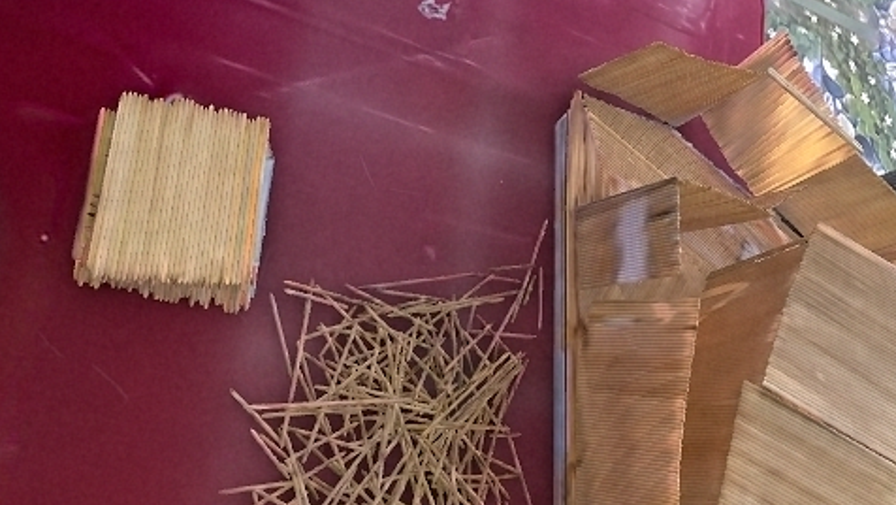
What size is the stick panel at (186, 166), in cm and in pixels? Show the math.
Physical size ≈ 6.9 cm
Opposite edges: (170, 278), (196, 103)
Apparent size = √((196 - 170)² + (278 - 103)²) = 177 px
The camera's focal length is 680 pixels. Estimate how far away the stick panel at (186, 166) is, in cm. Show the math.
Distance from the camera = focal length × physical size / apparent size = 680 × 6.9 / 177 = 26.5 cm
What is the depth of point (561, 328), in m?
0.33
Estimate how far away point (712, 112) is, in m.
0.38
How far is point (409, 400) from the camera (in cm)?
28.0
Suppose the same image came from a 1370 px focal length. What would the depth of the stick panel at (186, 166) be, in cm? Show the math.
Distance from the camera = focal length × physical size / apparent size = 1370 × 6.9 / 177 = 53.4 cm
